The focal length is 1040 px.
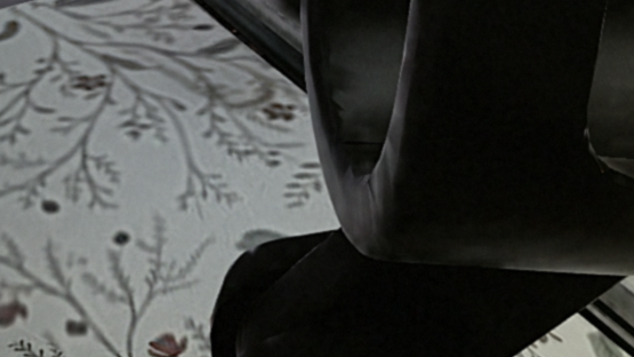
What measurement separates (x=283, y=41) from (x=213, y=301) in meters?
0.225

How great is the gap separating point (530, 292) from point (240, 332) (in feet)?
0.081

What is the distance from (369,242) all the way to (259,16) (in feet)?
1.576

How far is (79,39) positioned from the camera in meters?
0.510

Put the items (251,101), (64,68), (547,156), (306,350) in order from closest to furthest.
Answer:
(547,156), (306,350), (251,101), (64,68)

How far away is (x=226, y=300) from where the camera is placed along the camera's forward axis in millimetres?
89

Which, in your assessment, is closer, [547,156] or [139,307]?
[547,156]

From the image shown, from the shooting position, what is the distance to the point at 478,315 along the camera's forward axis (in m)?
0.085

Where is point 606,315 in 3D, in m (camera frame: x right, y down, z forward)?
(0.099, 0.047, 0.354)

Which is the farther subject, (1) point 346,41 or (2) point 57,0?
(2) point 57,0

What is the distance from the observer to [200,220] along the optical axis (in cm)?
38.0

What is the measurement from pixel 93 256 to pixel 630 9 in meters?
0.297

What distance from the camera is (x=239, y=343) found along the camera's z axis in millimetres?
89

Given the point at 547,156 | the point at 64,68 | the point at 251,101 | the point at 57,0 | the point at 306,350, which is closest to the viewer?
the point at 547,156

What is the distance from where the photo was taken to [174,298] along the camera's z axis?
344 mm

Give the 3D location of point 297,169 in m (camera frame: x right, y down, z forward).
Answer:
(-0.008, -0.003, 0.405)

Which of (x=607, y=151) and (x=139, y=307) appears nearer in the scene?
(x=607, y=151)

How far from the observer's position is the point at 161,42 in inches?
19.80

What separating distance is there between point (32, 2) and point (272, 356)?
50.3 cm

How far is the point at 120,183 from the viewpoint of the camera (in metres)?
0.403

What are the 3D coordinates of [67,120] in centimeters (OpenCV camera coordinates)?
(-10.6, -2.5, 44.5)

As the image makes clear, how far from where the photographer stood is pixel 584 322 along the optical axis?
32.5cm

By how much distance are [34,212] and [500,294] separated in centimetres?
32.8
